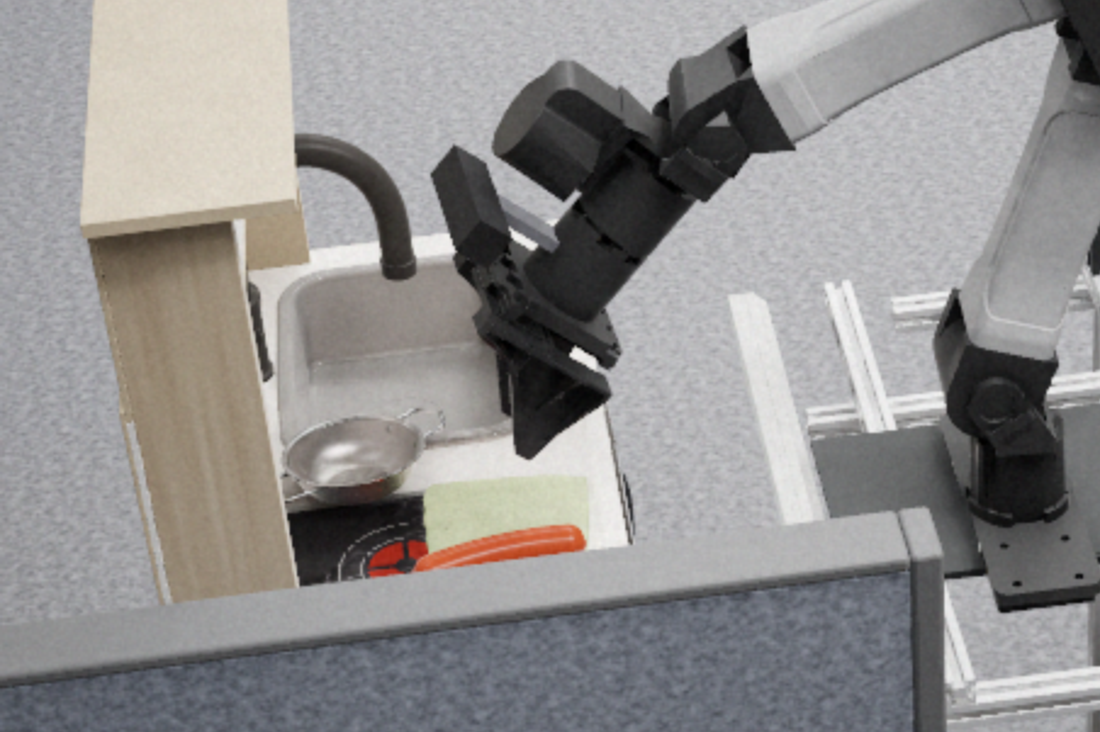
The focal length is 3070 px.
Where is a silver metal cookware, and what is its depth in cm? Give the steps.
Pixel: (388, 460)
Endpoints: (282, 465), (420, 454)
Apparent size = √((420 - 282)² + (465 - 454)²) = 138 px
Physical size ≈ 9.6 cm
Depth = focal length · physical size / apparent size = 3070 · 9.6 / 138 = 213.6 cm
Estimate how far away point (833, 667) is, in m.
1.654
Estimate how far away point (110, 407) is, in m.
3.352
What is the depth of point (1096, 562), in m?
1.966
